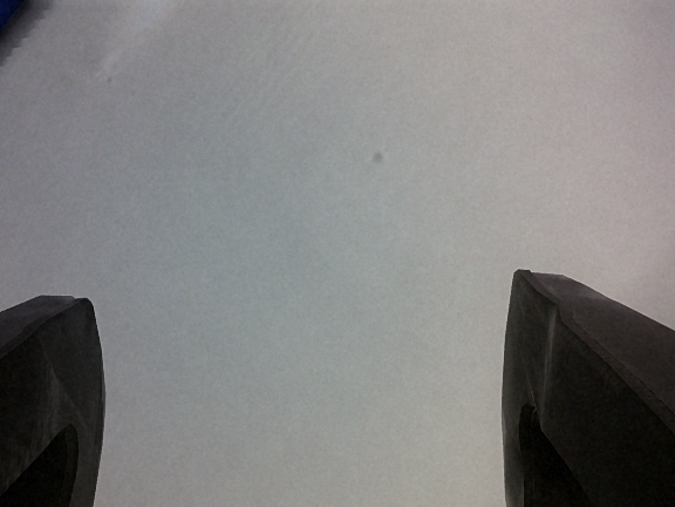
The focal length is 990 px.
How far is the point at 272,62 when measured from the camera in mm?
233

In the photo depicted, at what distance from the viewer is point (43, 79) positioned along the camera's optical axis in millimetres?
276

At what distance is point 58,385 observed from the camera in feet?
0.266

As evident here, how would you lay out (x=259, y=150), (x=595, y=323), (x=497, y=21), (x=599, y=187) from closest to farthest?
(x=595, y=323), (x=599, y=187), (x=497, y=21), (x=259, y=150)

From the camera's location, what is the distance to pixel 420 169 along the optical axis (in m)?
0.203

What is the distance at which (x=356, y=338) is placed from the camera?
0.651ft

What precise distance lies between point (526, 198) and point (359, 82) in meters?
0.050

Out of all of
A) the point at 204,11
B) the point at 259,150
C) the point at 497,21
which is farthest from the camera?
the point at 204,11

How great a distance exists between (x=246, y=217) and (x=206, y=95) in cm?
3.7

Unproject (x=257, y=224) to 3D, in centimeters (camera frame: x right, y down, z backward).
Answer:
(-1.8, -0.6, -22.0)

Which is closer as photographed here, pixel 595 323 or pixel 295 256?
pixel 595 323

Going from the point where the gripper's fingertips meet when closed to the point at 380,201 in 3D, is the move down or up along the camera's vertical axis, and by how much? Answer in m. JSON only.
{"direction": "up", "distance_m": 0.021}

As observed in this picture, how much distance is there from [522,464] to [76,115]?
0.664ft

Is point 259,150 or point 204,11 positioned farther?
point 204,11

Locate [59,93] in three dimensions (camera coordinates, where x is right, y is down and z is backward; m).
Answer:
(-0.076, -0.044, -0.271)

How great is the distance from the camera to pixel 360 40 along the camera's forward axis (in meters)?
0.221

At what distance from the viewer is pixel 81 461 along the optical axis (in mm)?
89

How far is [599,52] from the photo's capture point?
19.0cm

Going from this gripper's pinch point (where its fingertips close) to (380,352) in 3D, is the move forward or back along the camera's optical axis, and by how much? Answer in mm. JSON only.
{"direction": "forward", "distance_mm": 96}

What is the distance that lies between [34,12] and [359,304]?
151 millimetres

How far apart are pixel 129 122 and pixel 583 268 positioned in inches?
4.99

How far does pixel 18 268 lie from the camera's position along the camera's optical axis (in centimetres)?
25.7

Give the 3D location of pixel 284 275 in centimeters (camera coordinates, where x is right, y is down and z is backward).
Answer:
(-1.1, 0.5, -21.2)

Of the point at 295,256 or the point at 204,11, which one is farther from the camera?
the point at 204,11

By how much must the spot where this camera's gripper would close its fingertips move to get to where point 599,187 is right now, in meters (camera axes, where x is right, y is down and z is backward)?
(0.054, -0.022, -0.083)

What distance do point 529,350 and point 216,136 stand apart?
0.159 metres

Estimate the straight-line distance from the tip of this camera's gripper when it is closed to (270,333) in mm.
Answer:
111
